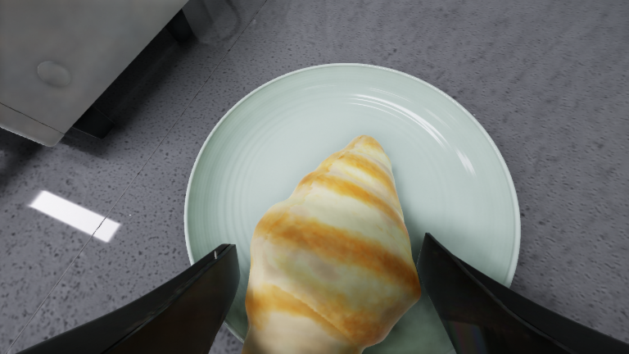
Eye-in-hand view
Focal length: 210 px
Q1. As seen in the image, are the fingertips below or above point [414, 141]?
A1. below

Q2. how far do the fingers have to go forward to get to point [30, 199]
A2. roughly 6.0 cm

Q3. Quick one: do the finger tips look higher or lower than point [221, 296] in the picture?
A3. higher

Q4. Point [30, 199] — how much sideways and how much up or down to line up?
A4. 24.2 cm left, then 0.2 cm up

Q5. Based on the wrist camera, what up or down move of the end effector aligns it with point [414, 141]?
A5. 5.0 cm up

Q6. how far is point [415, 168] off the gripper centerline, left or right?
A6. 6.6 cm right

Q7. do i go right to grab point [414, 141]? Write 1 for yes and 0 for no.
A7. 1

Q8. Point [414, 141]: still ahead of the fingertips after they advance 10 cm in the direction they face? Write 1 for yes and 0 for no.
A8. 0

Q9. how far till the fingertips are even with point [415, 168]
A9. roughly 5.5 cm

